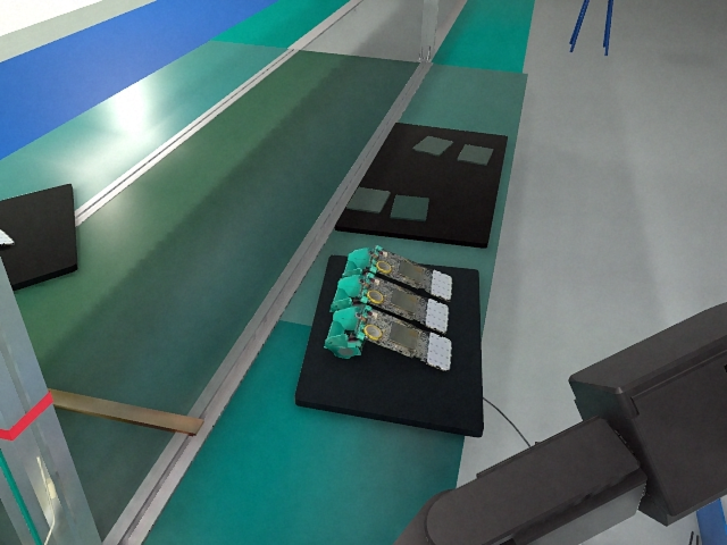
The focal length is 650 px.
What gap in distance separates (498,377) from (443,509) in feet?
5.02

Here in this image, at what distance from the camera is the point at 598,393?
0.46 meters

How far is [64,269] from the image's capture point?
1.06 m

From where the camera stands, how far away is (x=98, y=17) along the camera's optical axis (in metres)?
0.40

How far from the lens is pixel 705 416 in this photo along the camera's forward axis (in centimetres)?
43.7

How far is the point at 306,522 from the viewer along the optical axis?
2.290 feet

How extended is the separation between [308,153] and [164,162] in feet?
1.05

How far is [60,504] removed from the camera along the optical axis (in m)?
0.52

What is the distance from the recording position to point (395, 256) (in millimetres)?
1055

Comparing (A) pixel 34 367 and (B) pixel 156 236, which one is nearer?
(A) pixel 34 367

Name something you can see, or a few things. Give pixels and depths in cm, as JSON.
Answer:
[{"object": "small square panel", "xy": [404, 209], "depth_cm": 125.7}, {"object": "black slab", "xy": [453, 203], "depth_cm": 129.1}, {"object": "board", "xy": [403, 305], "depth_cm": 95.6}]

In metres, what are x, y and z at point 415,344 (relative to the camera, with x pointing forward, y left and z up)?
(0.893, -0.071, -0.100)

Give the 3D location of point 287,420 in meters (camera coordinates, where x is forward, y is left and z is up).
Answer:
(0.818, 0.095, -0.187)

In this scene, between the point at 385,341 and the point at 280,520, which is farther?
the point at 385,341

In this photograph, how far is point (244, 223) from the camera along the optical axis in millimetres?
1224

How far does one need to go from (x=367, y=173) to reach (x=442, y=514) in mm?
1035

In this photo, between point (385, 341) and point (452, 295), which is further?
point (452, 295)

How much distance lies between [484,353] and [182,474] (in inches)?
54.73
